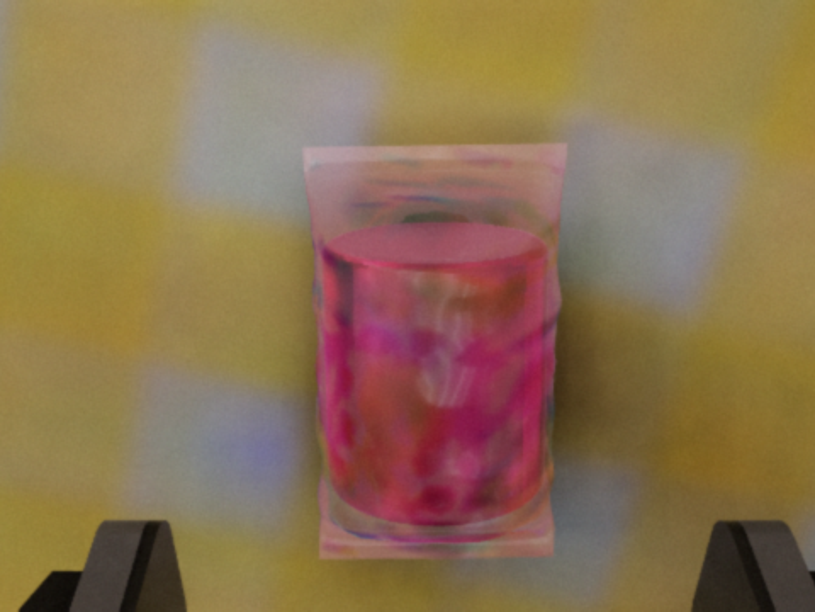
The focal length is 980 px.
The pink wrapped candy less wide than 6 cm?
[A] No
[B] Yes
B
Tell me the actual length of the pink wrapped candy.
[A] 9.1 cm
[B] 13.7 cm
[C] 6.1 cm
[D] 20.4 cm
C
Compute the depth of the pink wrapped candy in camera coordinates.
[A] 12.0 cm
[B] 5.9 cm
A
